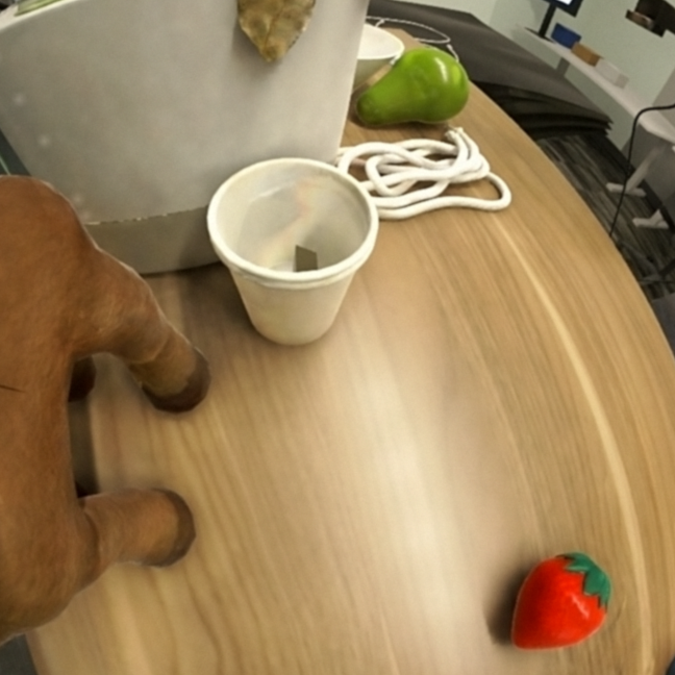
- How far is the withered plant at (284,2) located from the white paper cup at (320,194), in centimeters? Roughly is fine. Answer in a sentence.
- I'd say 8 centimeters.
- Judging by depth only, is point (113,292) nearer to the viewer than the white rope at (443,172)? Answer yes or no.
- Yes.
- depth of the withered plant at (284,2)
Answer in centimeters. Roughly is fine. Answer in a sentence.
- The depth is 8 centimeters.
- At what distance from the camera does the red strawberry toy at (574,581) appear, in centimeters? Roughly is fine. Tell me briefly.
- Looks like 11 centimeters.
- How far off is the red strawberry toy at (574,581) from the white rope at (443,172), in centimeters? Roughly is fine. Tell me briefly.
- Close to 23 centimeters.
